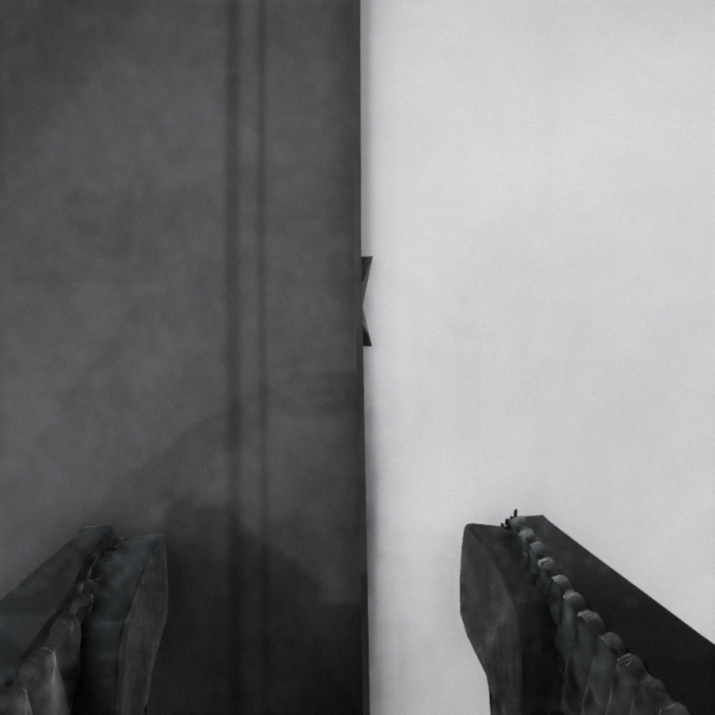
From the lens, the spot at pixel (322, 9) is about 12.4 cm away.
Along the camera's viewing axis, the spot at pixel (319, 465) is 12.0 cm out.
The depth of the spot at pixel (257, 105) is 12.2 cm.
